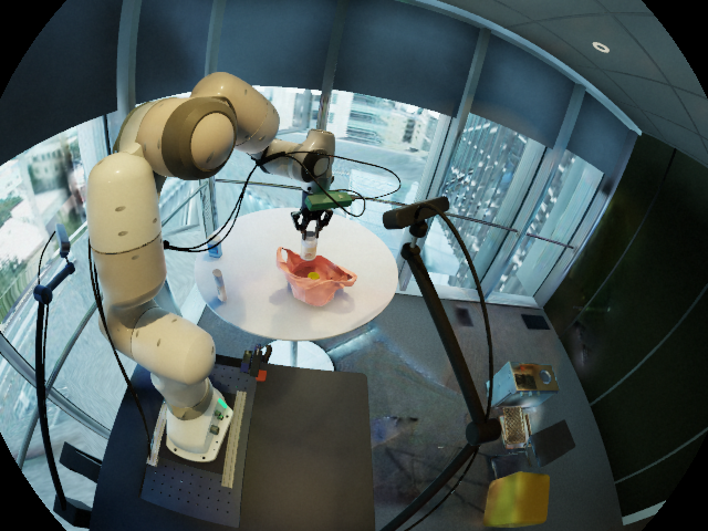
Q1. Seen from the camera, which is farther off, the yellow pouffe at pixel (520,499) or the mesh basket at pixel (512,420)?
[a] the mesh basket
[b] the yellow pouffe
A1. [a] the mesh basket

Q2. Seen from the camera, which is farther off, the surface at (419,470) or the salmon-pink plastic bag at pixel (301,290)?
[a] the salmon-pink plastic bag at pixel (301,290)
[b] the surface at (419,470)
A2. [b] the surface at (419,470)

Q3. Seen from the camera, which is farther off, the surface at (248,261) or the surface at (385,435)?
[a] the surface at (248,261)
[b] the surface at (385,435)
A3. [b] the surface at (385,435)

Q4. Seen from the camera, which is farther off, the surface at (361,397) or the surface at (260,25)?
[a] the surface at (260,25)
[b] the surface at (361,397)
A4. [a] the surface at (260,25)

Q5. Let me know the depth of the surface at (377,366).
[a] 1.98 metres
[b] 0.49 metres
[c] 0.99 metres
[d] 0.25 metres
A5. [a] 1.98 metres

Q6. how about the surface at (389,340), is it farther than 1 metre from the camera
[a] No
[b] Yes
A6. [b] Yes

